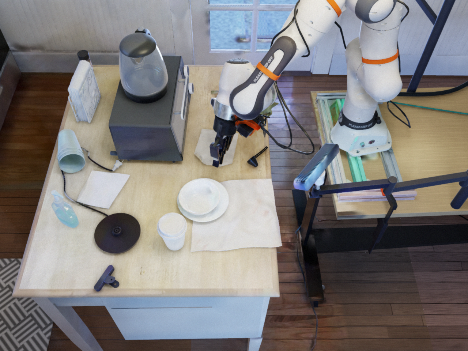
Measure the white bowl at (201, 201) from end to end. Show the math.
Real span ≈ 13.6 cm
Edges: (178, 197), (220, 197)
Span in pixels = 220 - 178 = 42 px
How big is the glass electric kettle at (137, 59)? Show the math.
Real span ≈ 23.1 cm
Edges: (129, 34), (152, 102)
Span in pixels = √((152 - 129)² + (102 - 34)²) = 72 px
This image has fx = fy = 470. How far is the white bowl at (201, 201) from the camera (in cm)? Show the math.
Depth = focal length × real span / span in pixels = 470 × 13.6 / 42 = 152.2 cm
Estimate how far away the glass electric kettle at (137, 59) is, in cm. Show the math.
Depth = focal length × real span / span in pixels = 470 × 23.1 / 72 = 150.8 cm
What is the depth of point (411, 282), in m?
2.40
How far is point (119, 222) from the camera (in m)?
1.52
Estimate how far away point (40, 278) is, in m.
1.42
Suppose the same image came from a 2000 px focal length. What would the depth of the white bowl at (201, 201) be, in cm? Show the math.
Depth = focal length × real span / span in pixels = 2000 × 13.6 / 42 = 647.6 cm
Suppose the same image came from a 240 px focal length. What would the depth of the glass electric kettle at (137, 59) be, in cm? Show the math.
Depth = focal length × real span / span in pixels = 240 × 23.1 / 72 = 77.0 cm
